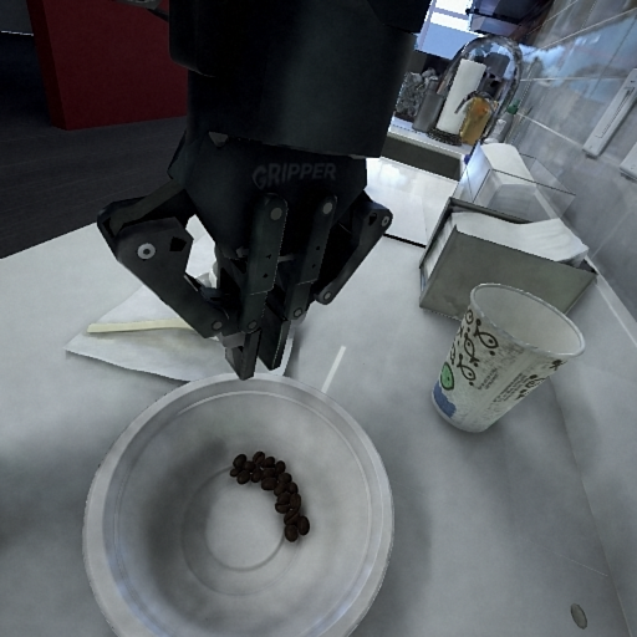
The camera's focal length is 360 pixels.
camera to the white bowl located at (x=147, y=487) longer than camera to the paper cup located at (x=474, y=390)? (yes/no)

no

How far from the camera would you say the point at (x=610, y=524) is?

about 10.5 inches

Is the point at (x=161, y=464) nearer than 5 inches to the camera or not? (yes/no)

no

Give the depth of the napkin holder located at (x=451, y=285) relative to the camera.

about 17.5 inches

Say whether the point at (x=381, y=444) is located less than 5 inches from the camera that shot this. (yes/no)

no

